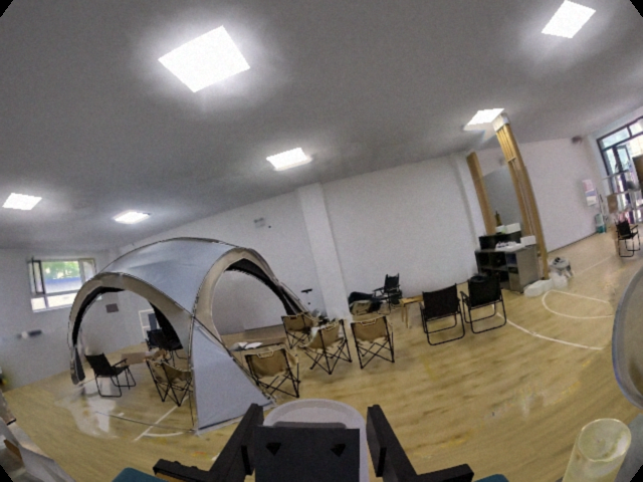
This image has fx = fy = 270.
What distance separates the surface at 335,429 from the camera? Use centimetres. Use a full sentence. The surface at 335,429 is at a depth of 5.7cm.
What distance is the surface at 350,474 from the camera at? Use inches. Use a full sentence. The surface at 350,474 appears at a camera distance of 2.0in.
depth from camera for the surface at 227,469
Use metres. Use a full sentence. The estimated depth of the surface at 227,469 from the camera is 0.078m.
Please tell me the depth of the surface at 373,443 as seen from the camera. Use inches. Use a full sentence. In camera coordinates, the surface at 373,443 has a depth of 4.4in.
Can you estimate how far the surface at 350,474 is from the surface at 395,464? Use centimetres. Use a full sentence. The actual distance between the surface at 395,464 and the surface at 350,474 is close to 5.3cm.
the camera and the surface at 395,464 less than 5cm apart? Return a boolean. false
